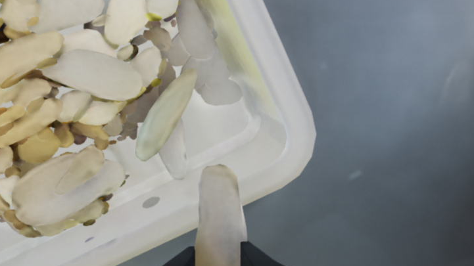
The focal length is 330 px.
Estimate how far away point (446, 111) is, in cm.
17.2
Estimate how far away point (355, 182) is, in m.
0.18
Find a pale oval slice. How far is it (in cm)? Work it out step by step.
Position in the image: (76, 71)
Endpoints: (86, 92), (101, 52)
Size in the image = √((101 − 86)² + (92 − 52)²) = 43 px
True size ≈ 1.7 cm
Depth = focal length × true size ÷ size in the image = 330 × 1.7 ÷ 43 = 13.0 cm
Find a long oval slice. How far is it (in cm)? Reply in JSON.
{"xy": [223, 215], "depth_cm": 11.2}
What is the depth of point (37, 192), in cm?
15.1
